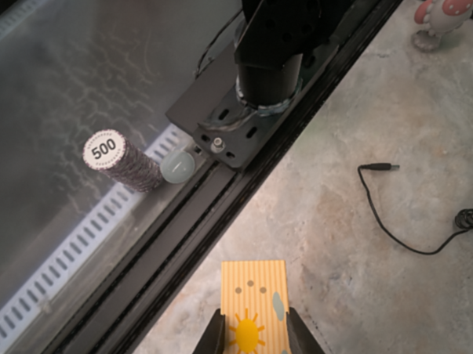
in-plane offset from the tool axis to the pink-and-white scalloped ornament - 8.6 in to the right, then 7.3 in up
Wrist-cam up/down from the tool axis toward the pale blue-green disc - up
the pale blue-green disc lateral offset from jaws - 3.2 in to the left
the pale blue-green disc depth (from camera) - 9.3 in
